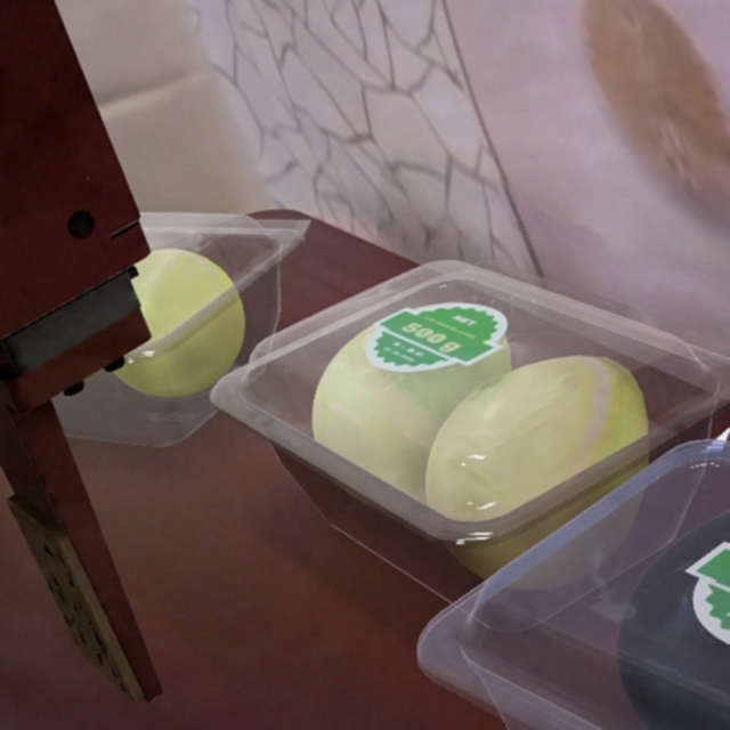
distance from the surface at 297,658 to the surface at 418,323 - 4.9 inches.
the surface at 388,363 / the surface at 11,371 distance - 11.4 inches.
the surface at 234,696 z distance from camera - 20.4 inches.
depth at the surface at 418,323 - 21.8 inches.
range to the surface at 11,371 - 9.9 inches.
camera depth of the surface at 438,716 - 19.1 inches.
the surface at 388,363-the surface at 81,521 closer to camera - The surface at 81,521.
